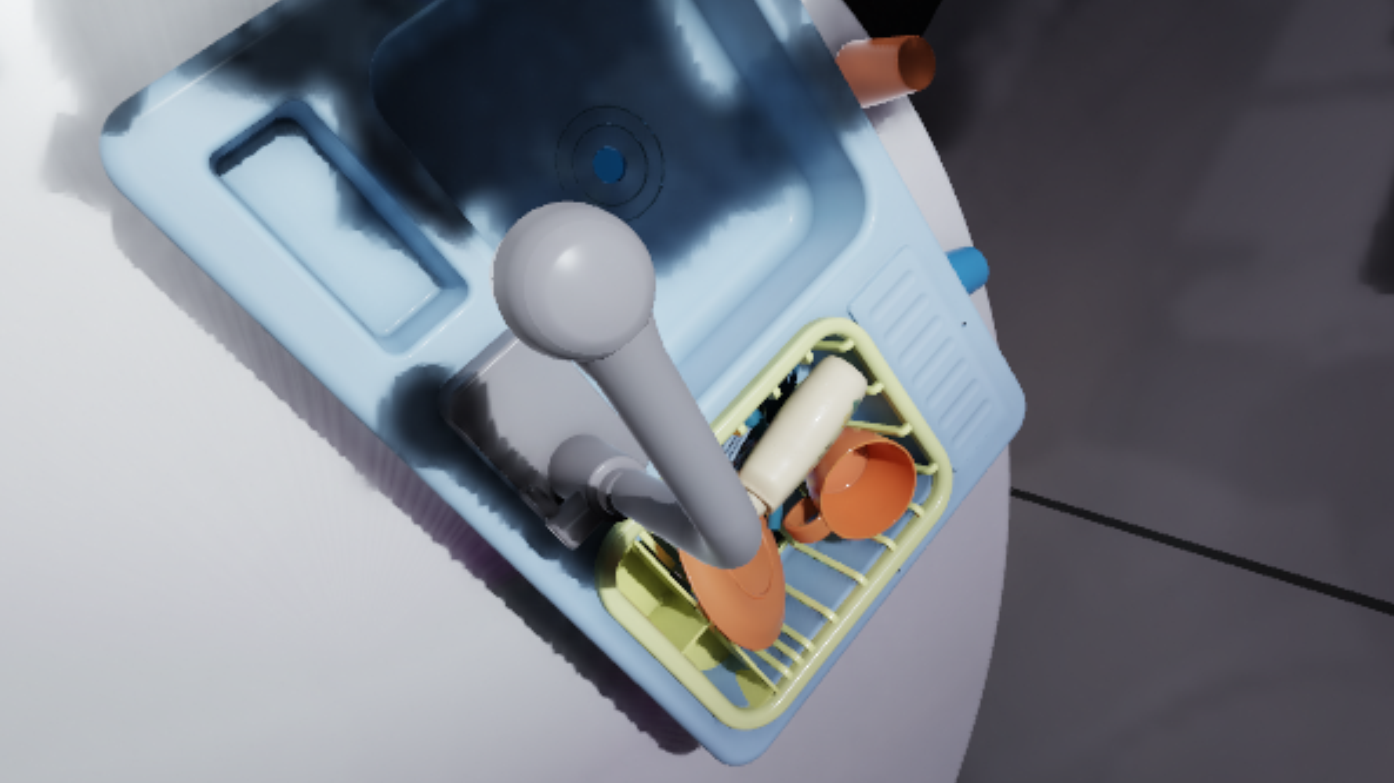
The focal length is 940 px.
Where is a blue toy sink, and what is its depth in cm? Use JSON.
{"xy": [410, 245], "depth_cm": 38.2}
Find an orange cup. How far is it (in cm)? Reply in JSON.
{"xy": [878, 480], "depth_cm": 53.0}
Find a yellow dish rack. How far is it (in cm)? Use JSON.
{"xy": [645, 581], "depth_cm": 46.9}
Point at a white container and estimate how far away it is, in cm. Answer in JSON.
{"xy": [833, 393], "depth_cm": 45.3}
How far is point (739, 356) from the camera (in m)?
0.446
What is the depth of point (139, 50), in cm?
37.6
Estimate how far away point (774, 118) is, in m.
0.485
